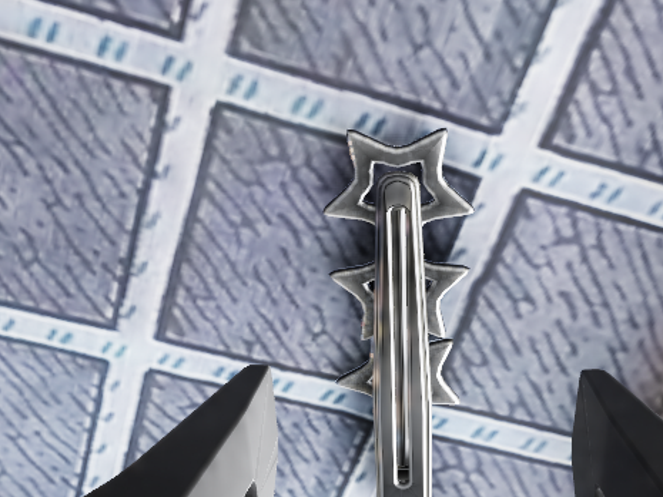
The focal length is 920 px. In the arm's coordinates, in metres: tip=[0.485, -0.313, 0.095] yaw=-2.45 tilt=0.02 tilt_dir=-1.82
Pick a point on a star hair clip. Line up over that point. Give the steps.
Star hair clip: pixel (404, 459)
Spot straight below the gripper: (423, 360)
Gap right in the picture ≈ -0.003 m
Gap up in the picture ≈ -0.019 m
Picture right, in the arm's axes = (cos(yaw), sin(yaw)) = (cos(-2.45), sin(-2.45)) = (-0.770, -0.638)
Picture up, in the arm's axes = (-sin(yaw), cos(yaw)) = (0.638, -0.770)
Move = gap right · picture right + gap up · picture up = -0.003 · (-0.770, -0.638) + (-0.019) · (0.638, -0.770) = (-0.010, 0.017) m
Target = tip + move = (0.485, -0.313) + (-0.010, 0.017) = (0.475, -0.296) m
Distance to move = √((-0.010)² + 0.017²) = 0.01972 m
Lined up before moving (within 0.02 m)? 0.01972 < 0.02, so yes
